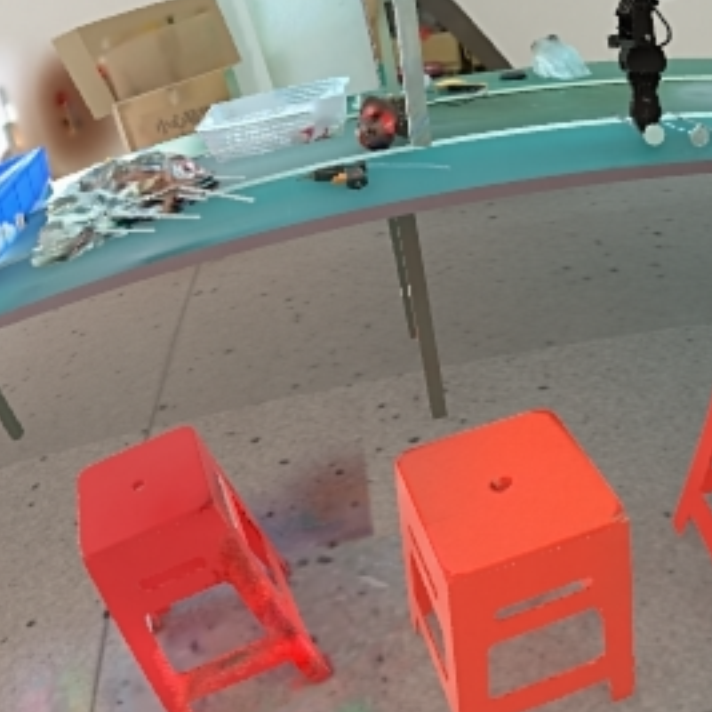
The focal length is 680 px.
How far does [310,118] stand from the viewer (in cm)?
160.5

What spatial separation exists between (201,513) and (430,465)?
0.35 m

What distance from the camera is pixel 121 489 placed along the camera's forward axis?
106.8 centimetres

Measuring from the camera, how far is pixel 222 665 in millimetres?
1120

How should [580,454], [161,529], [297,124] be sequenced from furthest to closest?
1. [297,124]
2. [161,529]
3. [580,454]

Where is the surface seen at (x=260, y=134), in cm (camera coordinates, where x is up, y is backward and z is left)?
(55.3, -162.7, 24.1)

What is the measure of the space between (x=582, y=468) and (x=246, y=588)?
57.9 centimetres

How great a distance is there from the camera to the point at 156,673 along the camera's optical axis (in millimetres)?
1078

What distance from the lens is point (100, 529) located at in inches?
39.26

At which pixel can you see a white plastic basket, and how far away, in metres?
(313, 108), 1.585 metres

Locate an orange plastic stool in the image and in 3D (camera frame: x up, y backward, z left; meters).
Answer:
(534, 508), at (-0.197, -0.854, -0.235)

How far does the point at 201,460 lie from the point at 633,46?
107.5 cm

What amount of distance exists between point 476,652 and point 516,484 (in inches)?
9.60

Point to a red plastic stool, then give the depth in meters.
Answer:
(172, 510), 0.996 meters

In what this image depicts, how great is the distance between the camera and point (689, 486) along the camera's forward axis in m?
1.24

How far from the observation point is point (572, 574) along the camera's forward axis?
0.83m

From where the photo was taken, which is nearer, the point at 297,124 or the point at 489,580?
the point at 489,580

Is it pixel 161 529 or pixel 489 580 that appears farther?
pixel 161 529

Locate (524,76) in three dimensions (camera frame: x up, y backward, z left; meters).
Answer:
(0.853, -1.884, -0.474)

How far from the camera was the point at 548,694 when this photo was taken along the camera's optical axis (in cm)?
95.9
